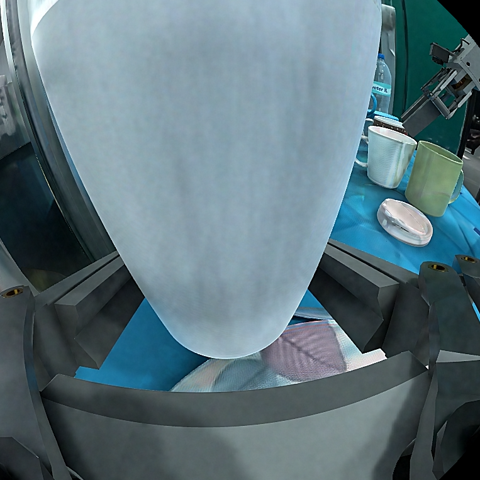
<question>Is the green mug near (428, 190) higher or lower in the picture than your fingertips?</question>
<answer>higher</answer>
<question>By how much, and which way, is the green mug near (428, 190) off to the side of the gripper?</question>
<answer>right by 29.9 cm</answer>
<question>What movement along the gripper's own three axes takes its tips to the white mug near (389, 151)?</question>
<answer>right by 25.4 cm, up by 11.1 cm, forward by 16.5 cm</answer>
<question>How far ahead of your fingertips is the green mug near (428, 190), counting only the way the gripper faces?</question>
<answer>about 11.9 cm</answer>
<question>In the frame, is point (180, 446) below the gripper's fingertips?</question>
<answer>yes</answer>
